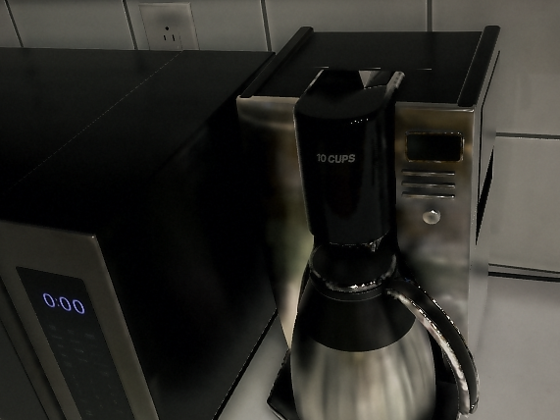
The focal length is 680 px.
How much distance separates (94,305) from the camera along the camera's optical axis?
22.21 inches

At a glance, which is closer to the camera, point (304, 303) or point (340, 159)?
point (340, 159)

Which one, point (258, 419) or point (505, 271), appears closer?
point (258, 419)

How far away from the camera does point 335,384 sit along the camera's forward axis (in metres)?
0.65

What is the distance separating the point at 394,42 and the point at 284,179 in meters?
0.19

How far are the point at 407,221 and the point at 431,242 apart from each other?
0.03 meters

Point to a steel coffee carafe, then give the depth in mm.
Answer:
(377, 344), 631 mm

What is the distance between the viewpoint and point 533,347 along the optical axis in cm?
80.1

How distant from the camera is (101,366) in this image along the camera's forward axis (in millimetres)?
615

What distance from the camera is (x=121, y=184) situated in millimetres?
573

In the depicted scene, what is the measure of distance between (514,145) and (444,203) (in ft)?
0.88

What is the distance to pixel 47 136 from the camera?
67.4 centimetres

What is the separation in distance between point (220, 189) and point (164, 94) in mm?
123

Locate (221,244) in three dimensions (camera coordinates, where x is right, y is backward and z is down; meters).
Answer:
(-0.062, -0.713, 0.037)

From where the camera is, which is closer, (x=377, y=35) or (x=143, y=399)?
(x=143, y=399)

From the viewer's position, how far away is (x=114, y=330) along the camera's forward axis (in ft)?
1.88

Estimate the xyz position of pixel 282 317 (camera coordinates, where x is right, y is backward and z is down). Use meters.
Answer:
(0.003, -0.777, 0.123)

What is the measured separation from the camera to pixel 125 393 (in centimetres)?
62.6
